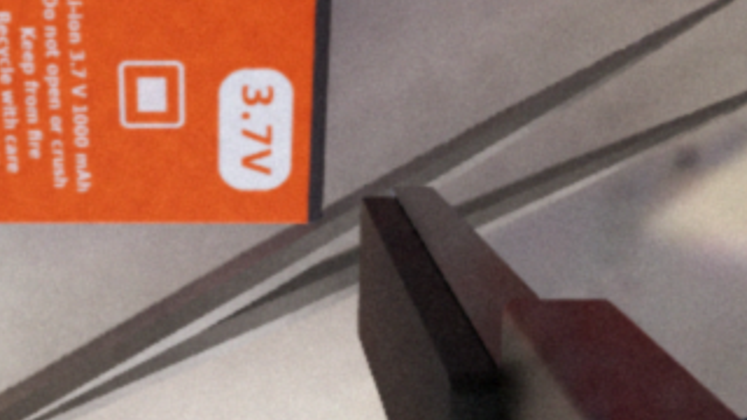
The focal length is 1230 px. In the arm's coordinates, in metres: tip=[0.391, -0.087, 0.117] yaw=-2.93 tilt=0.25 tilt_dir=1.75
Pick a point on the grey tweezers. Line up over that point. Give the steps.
Grey tweezers: at (250, 297)
Where the gripper would land: (76, 158)
Gap right in the picture ≈ 0.020 m
Gap up in the picture ≈ -0.019 m
Picture right, in the arm's axes = (cos(yaw), sin(yaw)) = (cos(-2.93), sin(-2.93)) = (-0.978, -0.210)
Picture up, in the arm's axes = (-sin(yaw), cos(yaw)) = (0.210, -0.978)
Move = gap right × picture right + gap up × picture up = 0.020 × (-0.978, -0.210) + (-0.019) × (0.210, -0.978) = (-0.024, 0.014) m
Goal = tip + move = (0.391, -0.087) + (-0.024, 0.014) = (0.367, -0.073) m
Length of the move = √((-0.024)² + 0.014²) = 0.028 m
Already lined up (within 0.02 m)? 0.028 ≥ 0.02, so no
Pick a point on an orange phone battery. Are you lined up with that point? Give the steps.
Orange phone battery: at (138, 43)
Where the gripper would land: (76, 158)
Gap right in the picture ≈ 0.007 m
Gap up in the picture ≈ 0.014 m
Picture right, in the arm's axes = (cos(yaw), sin(yaw)) = (cos(-2.93), sin(-2.93)) = (-0.978, -0.210)
Picture up, in the arm's axes = (-sin(yaw), cos(yaw)) = (0.210, -0.978)
Move = gap right × picture right + gap up × picture up = 0.007 × (-0.978, -0.210) + 0.014 × (0.210, -0.978) = (-0.004, -0.015) m
Goal = tip + move = (0.391, -0.087) + (-0.004, -0.015) = (0.387, -0.102) m
Length of the move = √((-0.004)² + (-0.015)²) = 0.016 m
Lined up (within 0.02 m)? 0.016 < 0.02, so yes
